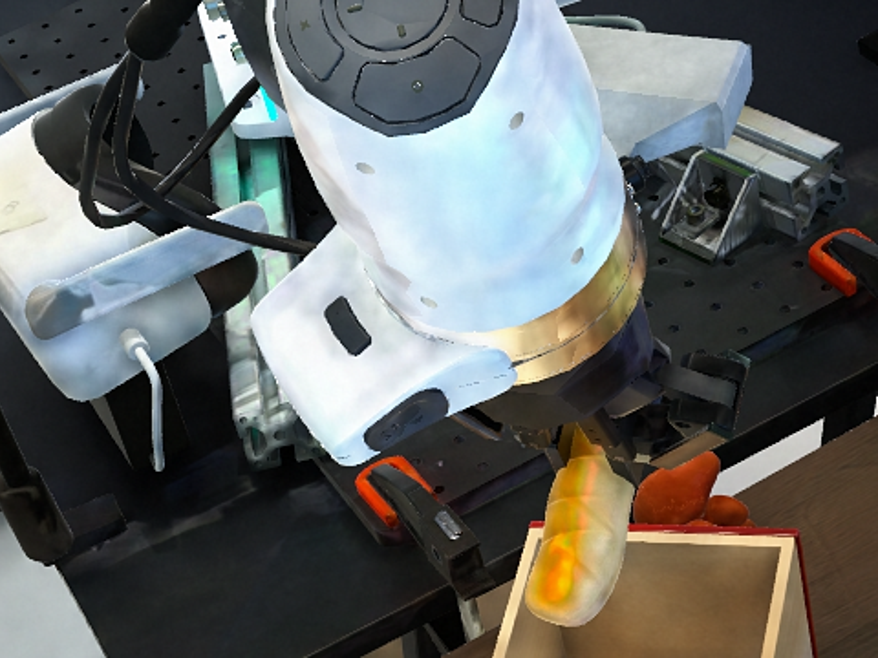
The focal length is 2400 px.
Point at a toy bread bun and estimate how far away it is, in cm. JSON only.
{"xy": [589, 496], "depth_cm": 94.4}
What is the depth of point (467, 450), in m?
1.193
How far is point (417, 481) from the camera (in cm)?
113.8
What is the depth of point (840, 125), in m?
1.339
